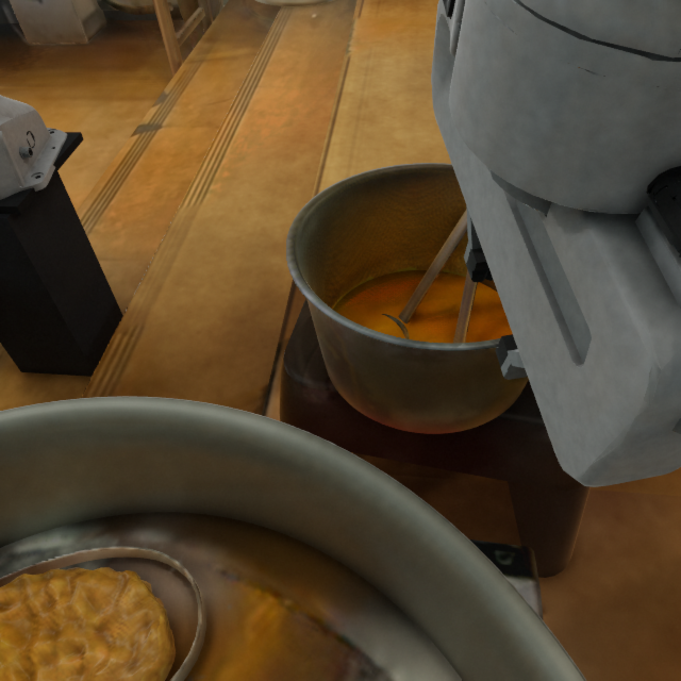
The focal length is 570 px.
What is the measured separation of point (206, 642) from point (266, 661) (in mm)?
32

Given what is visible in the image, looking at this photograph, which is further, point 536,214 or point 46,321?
point 46,321

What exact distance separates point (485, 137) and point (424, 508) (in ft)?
0.461

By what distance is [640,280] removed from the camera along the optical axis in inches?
5.76

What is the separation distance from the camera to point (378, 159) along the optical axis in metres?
1.042

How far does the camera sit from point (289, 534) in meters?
0.320

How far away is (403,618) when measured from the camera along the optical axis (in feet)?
0.951

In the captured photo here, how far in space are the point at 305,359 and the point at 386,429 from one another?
0.084 metres

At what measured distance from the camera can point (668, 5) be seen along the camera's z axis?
0.109 metres

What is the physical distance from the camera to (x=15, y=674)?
26.7 cm

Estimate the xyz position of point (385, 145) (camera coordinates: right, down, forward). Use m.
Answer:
(0.086, -0.371, 1.075)

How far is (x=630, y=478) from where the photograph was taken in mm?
182

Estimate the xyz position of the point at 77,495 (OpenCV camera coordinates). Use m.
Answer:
(-0.146, 0.086, 0.314)

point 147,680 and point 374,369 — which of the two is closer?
point 147,680

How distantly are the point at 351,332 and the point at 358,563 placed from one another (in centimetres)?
12.5

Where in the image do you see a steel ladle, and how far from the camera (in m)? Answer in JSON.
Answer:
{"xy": [455, 233], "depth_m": 0.420}

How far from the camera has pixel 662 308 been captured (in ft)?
0.467

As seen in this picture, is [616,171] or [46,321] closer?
[616,171]
